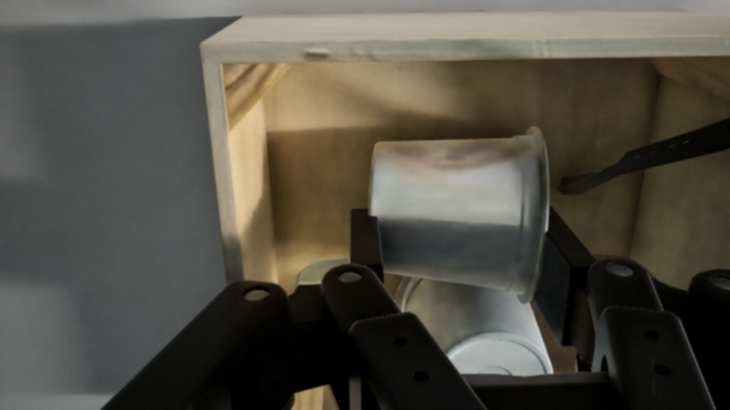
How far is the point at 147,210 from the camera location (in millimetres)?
205

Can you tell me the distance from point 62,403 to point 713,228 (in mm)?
232

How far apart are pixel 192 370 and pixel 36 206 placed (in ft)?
0.45

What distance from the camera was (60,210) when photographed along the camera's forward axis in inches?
8.03

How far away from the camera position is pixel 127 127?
0.19m

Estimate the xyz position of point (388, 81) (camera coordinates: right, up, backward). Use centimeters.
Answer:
(0.7, 3.8, -18.6)

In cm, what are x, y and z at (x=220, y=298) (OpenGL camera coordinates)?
(-2.8, -1.8, -11.6)

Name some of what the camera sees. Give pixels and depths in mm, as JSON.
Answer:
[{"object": "silvery white container", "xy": [446, 233], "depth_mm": 157}]

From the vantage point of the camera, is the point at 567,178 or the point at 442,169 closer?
the point at 442,169

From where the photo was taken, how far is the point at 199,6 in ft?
0.59

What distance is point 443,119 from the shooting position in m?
0.19

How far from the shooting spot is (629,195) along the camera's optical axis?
0.668ft

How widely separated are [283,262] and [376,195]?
0.207ft

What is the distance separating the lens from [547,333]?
22.4 centimetres

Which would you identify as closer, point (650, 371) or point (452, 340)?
point (650, 371)

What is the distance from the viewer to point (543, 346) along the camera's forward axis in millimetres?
177

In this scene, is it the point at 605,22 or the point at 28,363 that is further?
the point at 28,363

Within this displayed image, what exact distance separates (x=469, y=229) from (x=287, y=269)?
78 millimetres
